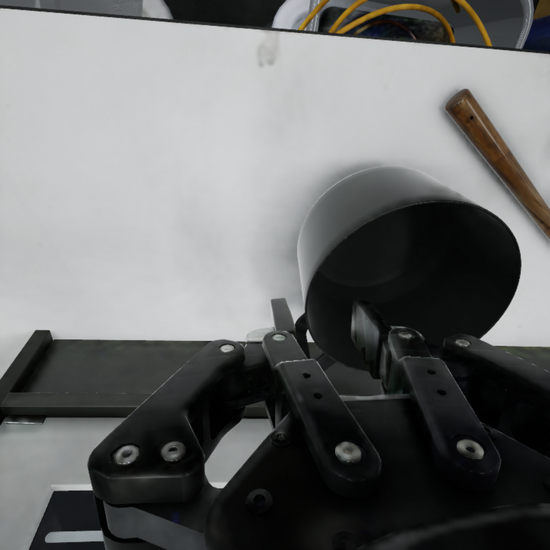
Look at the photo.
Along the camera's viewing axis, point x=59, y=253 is 27.4 centimetres out.
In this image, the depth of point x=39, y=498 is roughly 21.4 centimetres.
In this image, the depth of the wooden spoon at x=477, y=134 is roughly 23.5 centimetres.
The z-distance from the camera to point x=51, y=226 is 26.1 centimetres.
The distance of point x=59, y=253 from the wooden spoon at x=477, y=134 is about 31.1 centimetres.
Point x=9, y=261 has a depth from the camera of 27.5 centimetres.
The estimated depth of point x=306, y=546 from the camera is 6.1 centimetres.
